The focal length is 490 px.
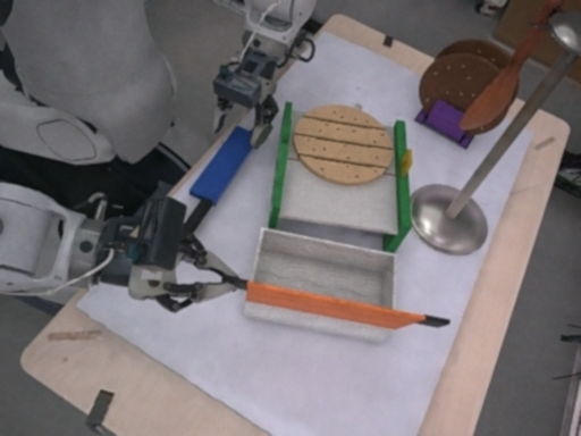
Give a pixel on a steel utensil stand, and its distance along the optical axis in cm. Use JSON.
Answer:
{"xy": [434, 216], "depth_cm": 86.0}

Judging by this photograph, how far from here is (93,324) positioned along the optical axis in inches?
27.96

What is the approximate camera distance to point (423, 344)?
74.5 cm

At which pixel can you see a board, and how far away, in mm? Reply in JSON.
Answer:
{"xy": [300, 185], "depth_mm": 773}

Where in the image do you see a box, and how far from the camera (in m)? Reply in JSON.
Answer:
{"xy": [280, 294], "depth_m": 0.581}

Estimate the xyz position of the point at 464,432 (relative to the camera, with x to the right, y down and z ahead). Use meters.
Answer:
(0.250, 0.307, 0.706)

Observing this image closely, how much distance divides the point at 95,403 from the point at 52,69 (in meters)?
0.488

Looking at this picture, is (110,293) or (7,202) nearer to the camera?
(7,202)

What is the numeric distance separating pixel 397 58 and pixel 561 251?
1.004 m

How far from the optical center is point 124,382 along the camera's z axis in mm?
675

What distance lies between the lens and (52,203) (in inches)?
20.64

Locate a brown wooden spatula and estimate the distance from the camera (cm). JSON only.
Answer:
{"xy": [494, 94], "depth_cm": 68.8}

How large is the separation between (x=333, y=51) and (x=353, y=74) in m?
0.078

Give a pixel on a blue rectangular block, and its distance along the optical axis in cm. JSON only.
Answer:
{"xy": [218, 172], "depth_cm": 84.2}

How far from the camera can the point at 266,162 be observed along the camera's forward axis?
888mm

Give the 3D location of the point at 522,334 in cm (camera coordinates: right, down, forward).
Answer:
(70.8, 35.5, 149.7)

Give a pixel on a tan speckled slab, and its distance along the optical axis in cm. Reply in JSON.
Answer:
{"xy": [346, 135], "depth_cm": 83.1}

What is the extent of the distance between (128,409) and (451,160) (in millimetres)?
710

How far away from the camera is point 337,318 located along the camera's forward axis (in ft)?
2.202

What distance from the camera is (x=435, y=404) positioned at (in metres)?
0.720

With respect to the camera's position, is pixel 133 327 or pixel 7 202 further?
pixel 133 327

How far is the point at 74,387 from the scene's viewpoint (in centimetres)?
66.2

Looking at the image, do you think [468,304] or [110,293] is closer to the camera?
[110,293]
